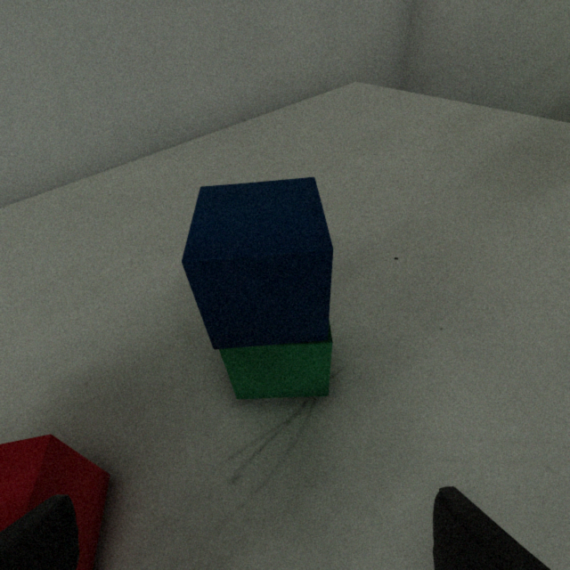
The alignment correction needed for the blue cube near (275, 242) in the gripper's own frame is 0 in right and 3 in up.
The green cube near (277, 380) lies roughly 3 in from the fingertips.
To center on pixel (411, 498), the arm must translate right.
Compared with the jaws, pixel (108, 223) is off to the left.
Pixel (247, 442) lies to the gripper's left.
The distance from the camera to the blue cube near (275, 242) comes out to 4 in.
To bring the jaws onto pixel (108, 223) vertically in the wrist view, the gripper should travel 3 in up.
